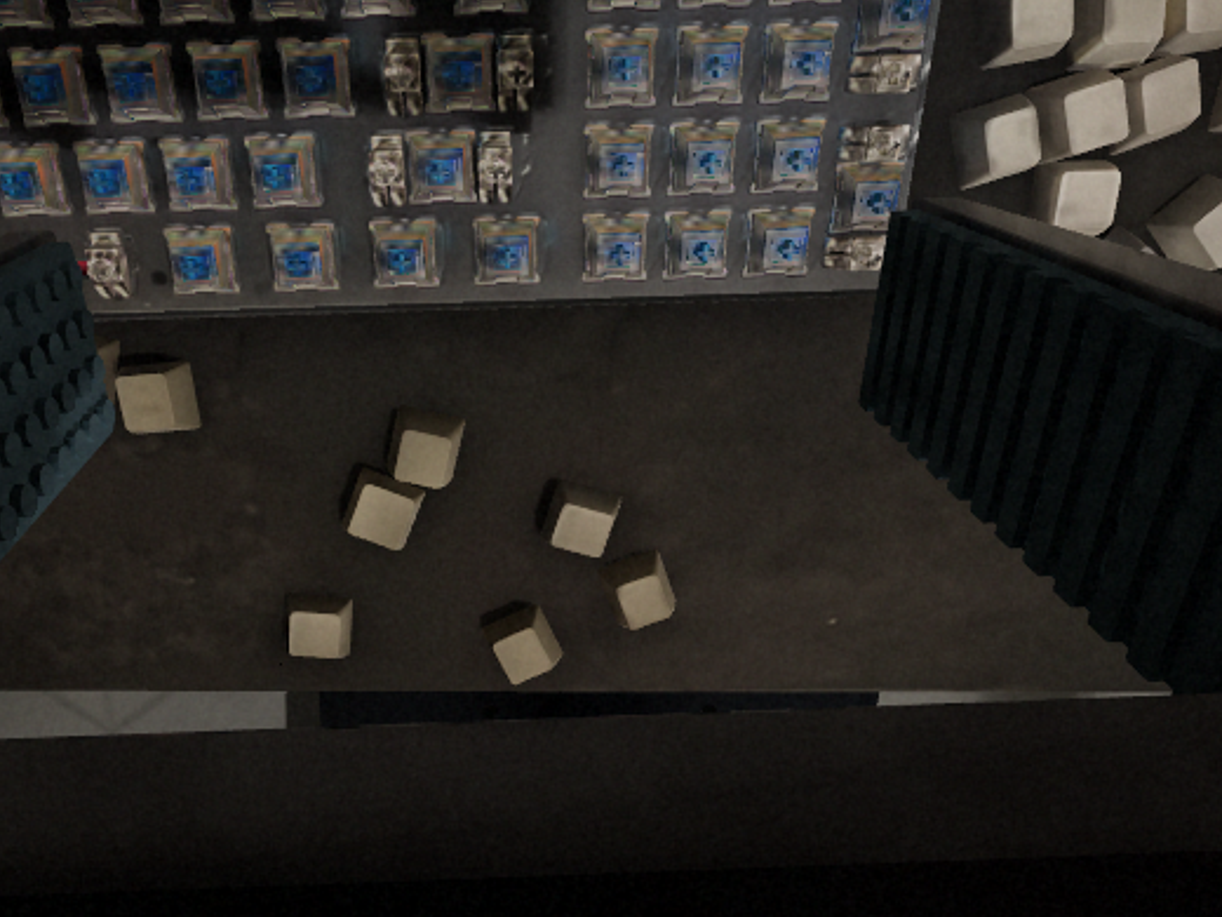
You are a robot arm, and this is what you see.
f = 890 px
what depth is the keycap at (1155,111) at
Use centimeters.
21.3 cm.
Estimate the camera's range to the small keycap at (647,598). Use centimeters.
24.8 cm.
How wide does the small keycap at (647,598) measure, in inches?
0.7 in.
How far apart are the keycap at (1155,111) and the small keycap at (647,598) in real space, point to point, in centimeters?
17.0 cm.
